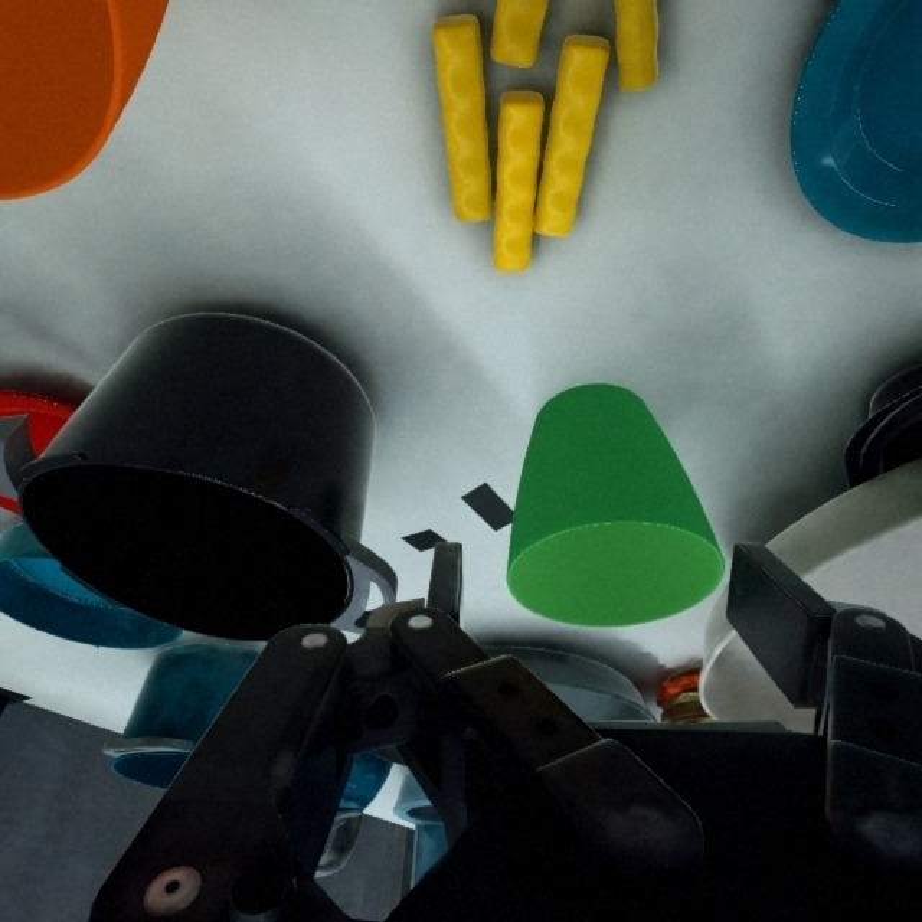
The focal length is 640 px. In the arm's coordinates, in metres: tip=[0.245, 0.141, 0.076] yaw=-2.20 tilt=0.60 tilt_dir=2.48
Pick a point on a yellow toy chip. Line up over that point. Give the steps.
Yellow toy chip: pixel (574, 131)
Where the gripper would land: (559, 309)
Error right in the image ~ -0.003 m
Error up in the image ~ 0.068 m
Image right, in the arm's axes = (cos(yaw), sin(yaw)) = (cos(-2.20), sin(-2.20)) = (-0.589, -0.808)
Image up, in the arm's axes = (-sin(yaw), cos(yaw)) = (0.808, -0.589)
Move = error right * image right + error up * image up = -0.003 * (-0.589, -0.808) + 0.068 * (0.808, -0.589) = (0.057, -0.038) m
Target = tip + move = (0.245, 0.141) + (0.057, -0.038) = (0.302, 0.103) m
Length of the move = sqrt(0.057**2 + (-0.038)**2) = 0.069 m
Lined up already (within 0.02 m)? 0.069 >= 0.02, so no
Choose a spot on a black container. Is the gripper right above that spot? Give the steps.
Black container: pixel (235, 497)
Where the gripper would land: (559, 309)
Error right in the image ~ -0.145 m
Error up in the image ~ -0.097 m
Image right, in the arm's axes = (cos(yaw), sin(yaw)) = (cos(-2.20), sin(-2.20)) = (-0.589, -0.808)
Image up, in the arm's axes = (-sin(yaw), cos(yaw)) = (0.808, -0.589)
Move = error right * image right + error up * image up = -0.145 * (-0.589, -0.808) + (-0.097) * (0.808, -0.589) = (0.007, 0.174) m
Target = tip + move = (0.245, 0.141) + (0.007, 0.174) = (0.252, 0.315) m
Length of the move = sqrt(0.007**2 + 0.174**2) = 0.174 m
Lined up (within 0.02 m)? 0.174 >= 0.02, so no
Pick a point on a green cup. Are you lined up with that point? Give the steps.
Green cup: pixel (644, 549)
Where the gripper would land: (559, 309)
Error right in the image ~ 0.042 m
Error up in the image ~ -0.087 m
Image right, in the arm's axes = (cos(yaw), sin(yaw)) = (cos(-2.20), sin(-2.20)) = (-0.589, -0.808)
Image up, in the arm's axes = (-sin(yaw), cos(yaw)) = (0.808, -0.589)
Move = error right * image right + error up * image up = 0.042 * (-0.589, -0.808) + (-0.087) * (0.808, -0.589) = (-0.095, 0.017) m
Target = tip + move = (0.245, 0.141) + (-0.095, 0.017) = (0.150, 0.158) m
Length of the move = sqrt((-0.095)**2 + 0.017**2) = 0.097 m
Lined up (within 0.02 m)? 0.097 >= 0.02, so no
